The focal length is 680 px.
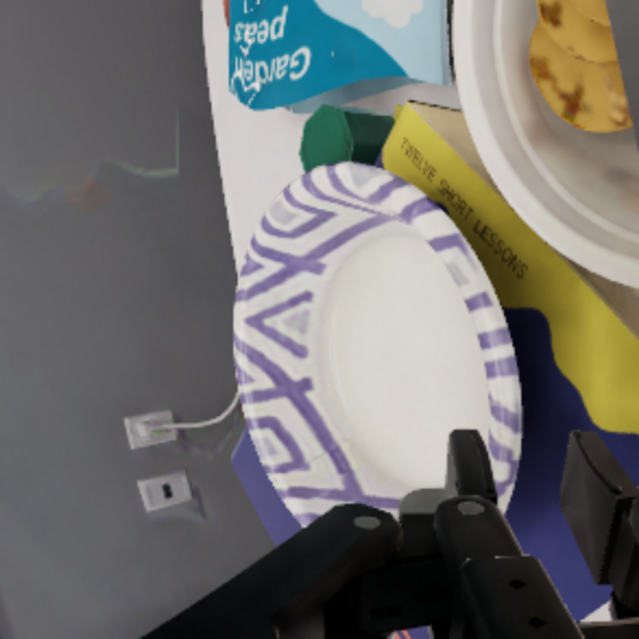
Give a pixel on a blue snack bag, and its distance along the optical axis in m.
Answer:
[315, 9], 0.299 m

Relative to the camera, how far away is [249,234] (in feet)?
1.42

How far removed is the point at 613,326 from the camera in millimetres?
191

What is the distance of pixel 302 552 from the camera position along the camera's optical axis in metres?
0.10

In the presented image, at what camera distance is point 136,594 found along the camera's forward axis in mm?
1380

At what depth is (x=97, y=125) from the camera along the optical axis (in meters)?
1.52

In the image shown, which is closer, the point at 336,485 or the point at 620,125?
the point at 620,125

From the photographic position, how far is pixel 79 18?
59.98 inches

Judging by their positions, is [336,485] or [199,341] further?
[199,341]

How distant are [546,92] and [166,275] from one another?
1432 millimetres

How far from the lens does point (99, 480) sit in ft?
4.56

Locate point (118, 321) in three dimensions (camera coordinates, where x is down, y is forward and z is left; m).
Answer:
(0.014, 1.481, 0.444)

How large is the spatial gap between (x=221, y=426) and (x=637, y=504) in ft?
4.94

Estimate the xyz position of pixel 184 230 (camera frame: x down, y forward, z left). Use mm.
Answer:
(-208, 1613, 326)

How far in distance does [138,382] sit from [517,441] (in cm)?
138.1

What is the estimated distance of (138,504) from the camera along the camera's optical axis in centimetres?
142.7

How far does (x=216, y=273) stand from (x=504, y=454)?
4.913ft
